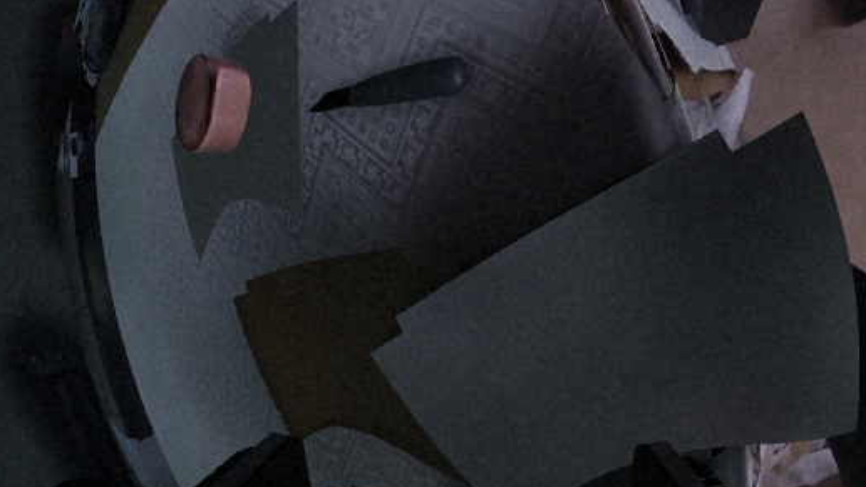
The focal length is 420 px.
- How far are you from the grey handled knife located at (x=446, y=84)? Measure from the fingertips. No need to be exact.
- 17 centimeters
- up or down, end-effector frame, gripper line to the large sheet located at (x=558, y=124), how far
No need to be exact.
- Up: 11 centimeters
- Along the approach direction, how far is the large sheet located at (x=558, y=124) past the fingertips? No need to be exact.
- 10 centimeters
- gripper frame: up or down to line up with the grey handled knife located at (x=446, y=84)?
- Up
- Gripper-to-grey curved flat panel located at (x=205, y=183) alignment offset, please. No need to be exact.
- Left: 29 centimeters, up: 10 centimeters
